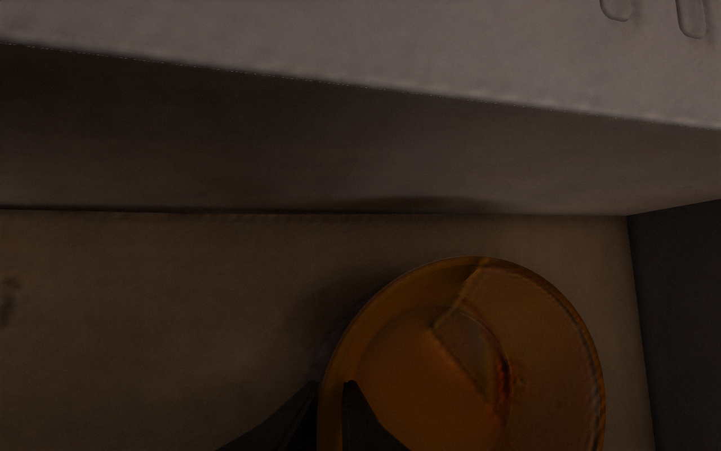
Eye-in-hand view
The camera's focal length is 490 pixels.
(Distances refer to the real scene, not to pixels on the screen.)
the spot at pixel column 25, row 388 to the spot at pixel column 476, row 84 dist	13.1 cm
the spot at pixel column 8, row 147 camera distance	8.1 cm
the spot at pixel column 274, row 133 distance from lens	7.9 cm
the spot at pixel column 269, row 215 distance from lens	15.3 cm
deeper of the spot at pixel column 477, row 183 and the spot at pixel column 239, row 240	the spot at pixel column 239, row 240
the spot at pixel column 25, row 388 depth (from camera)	12.4 cm
